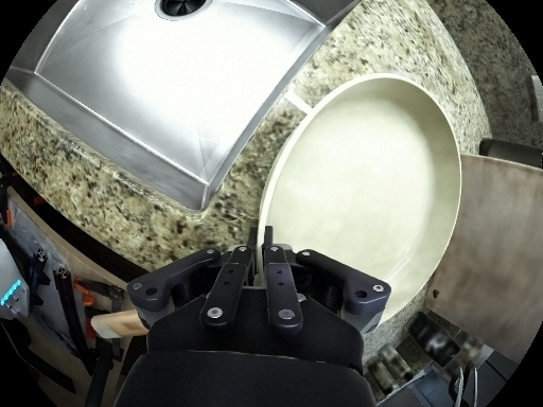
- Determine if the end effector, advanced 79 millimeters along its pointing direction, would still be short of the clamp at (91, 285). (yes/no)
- no
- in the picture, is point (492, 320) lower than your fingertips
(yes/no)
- Yes.
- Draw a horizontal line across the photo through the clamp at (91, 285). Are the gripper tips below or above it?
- The gripper tips appear above the clamp at (91, 285) in the photo.
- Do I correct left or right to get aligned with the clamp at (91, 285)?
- That's left.
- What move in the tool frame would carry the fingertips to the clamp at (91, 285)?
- Shift 311 millimeters left, 133 millimeters down and 39 millimeters forward.
